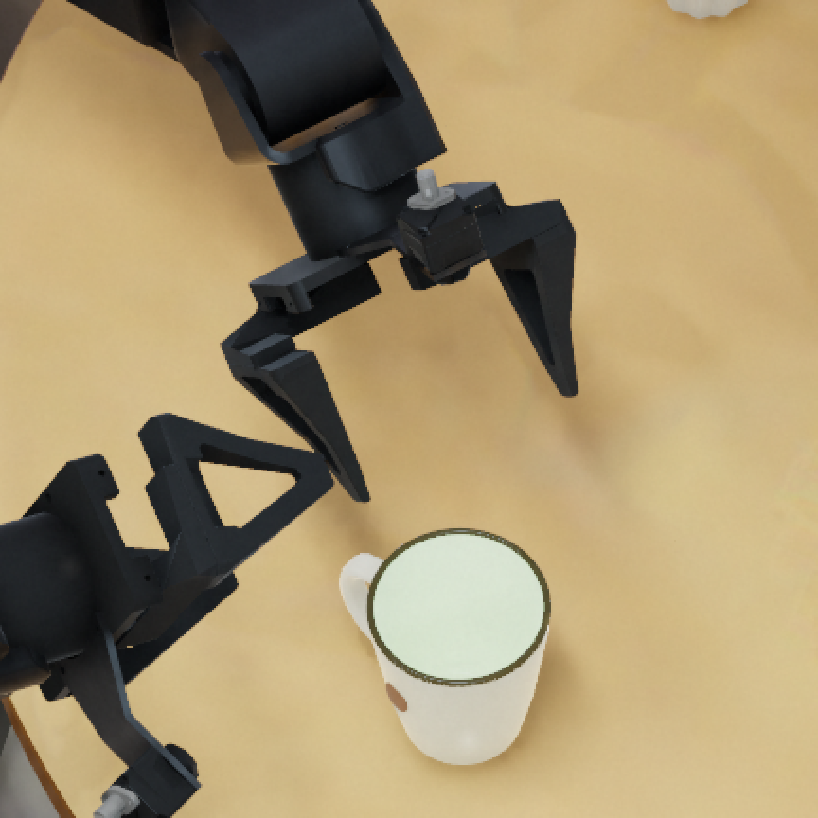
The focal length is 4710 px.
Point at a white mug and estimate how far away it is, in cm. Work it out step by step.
Position in the image: (451, 639)
Edge pixels: (419, 536), (513, 740)
Span in the image = sqrt((513 - 419)^2 + (740 - 536)^2) = 225 px
True span: about 10.1 cm
Depth = focal length * true span / span in the image = 4710 * 10.1 / 225 = 211.4 cm
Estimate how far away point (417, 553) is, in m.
2.012
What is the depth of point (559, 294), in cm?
199.1
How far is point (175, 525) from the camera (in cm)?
178.7
